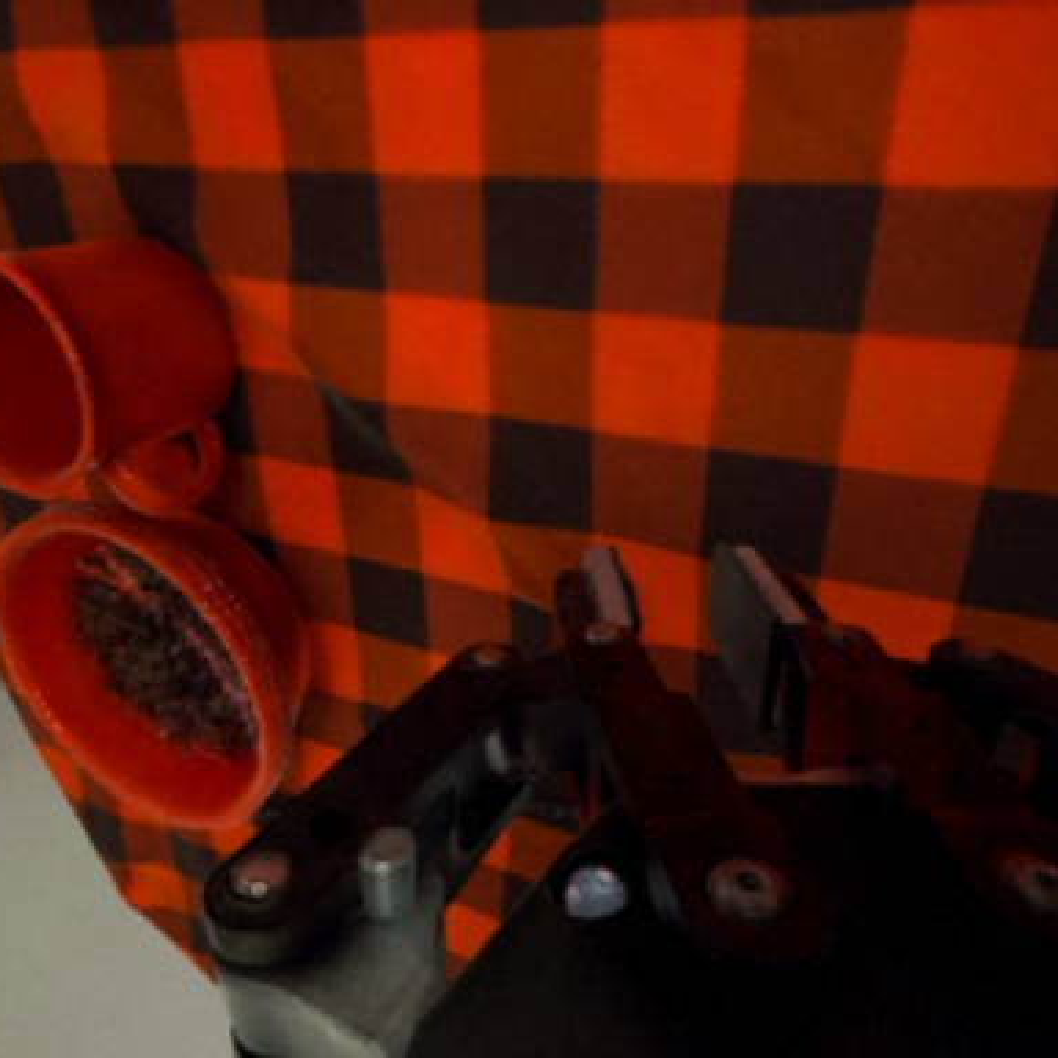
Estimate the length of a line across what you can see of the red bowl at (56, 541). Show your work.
Actual size ≈ 16.0 cm
Edge pixels: (4, 540), (264, 800)
Size in the image = √((264 - 4)² + (800 - 540)²) = 368 px
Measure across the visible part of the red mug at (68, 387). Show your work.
Actual size ≈ 9.0 cm
Edge pixels: (68, 245), (68, 493)
Size in the image = 493 - 245 = 248 px
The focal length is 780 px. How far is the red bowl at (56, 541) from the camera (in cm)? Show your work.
Distance from the camera = focal length · actual size / size in the image = 780 · 16.0 / 368 = 33.9 cm
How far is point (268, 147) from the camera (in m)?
0.29
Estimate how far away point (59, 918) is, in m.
0.73
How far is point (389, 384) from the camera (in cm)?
29.6
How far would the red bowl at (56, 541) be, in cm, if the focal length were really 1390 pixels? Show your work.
Distance from the camera = focal length · actual size / size in the image = 1390 · 16.0 / 368 = 60.4 cm
